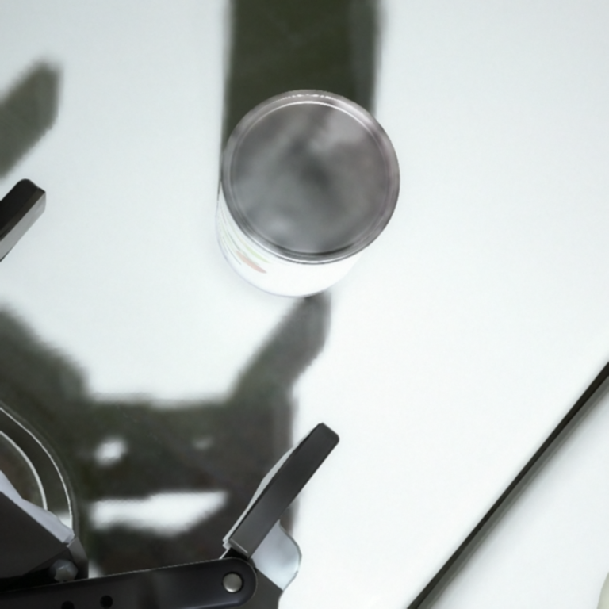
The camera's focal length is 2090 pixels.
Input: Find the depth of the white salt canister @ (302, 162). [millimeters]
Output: 486 millimeters
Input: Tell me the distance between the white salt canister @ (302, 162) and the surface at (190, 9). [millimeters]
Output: 110 millimeters
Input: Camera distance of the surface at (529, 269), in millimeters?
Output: 578 millimeters
